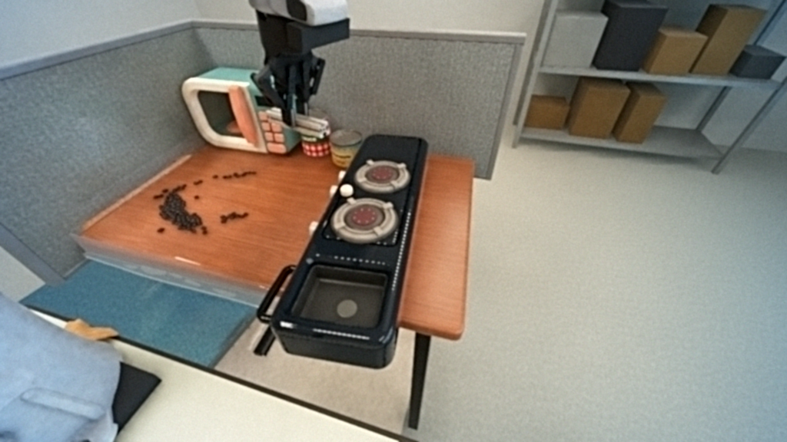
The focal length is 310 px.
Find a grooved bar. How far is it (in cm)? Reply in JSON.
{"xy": [310, 128], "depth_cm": 51.9}
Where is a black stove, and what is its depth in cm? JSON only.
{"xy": [381, 214], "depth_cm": 44.2}
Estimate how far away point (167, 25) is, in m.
0.60
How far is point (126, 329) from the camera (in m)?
1.12
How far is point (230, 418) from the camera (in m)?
0.30
